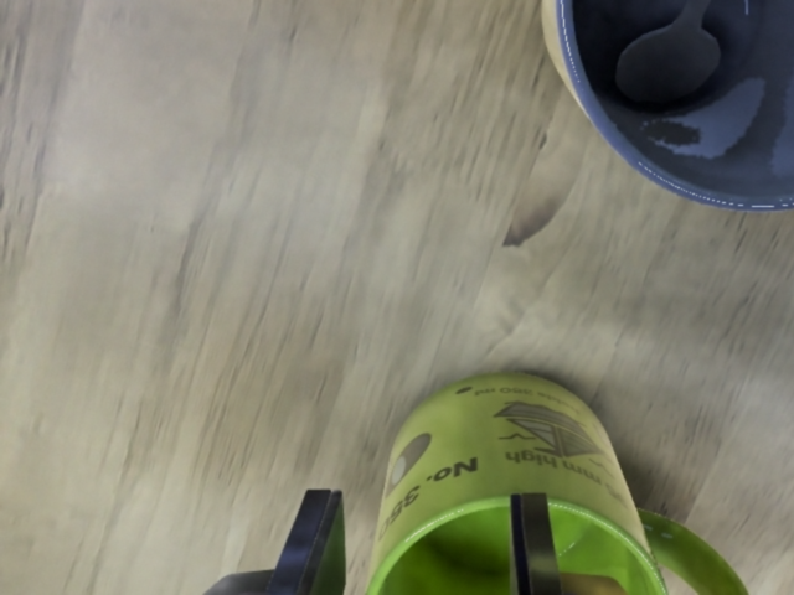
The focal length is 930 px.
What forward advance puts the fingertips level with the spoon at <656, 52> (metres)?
Estimated 0.118 m.

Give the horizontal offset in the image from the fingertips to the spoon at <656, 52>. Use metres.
0.063 m to the right, more or less.

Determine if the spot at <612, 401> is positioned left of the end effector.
no

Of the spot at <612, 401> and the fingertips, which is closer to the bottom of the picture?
The fingertips are closer to the bottom edge than the spot at <612, 401>.

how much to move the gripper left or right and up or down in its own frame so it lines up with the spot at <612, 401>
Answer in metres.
To line the gripper up with the spot at <612, 401> in its own frame, it should move 0.059 m to the right and 0.033 m down.

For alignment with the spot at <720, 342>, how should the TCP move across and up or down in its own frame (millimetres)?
Move the gripper 96 mm to the right and 11 mm down.

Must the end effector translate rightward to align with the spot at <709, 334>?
yes

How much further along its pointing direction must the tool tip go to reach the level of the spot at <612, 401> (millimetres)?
That'd be 150 mm.

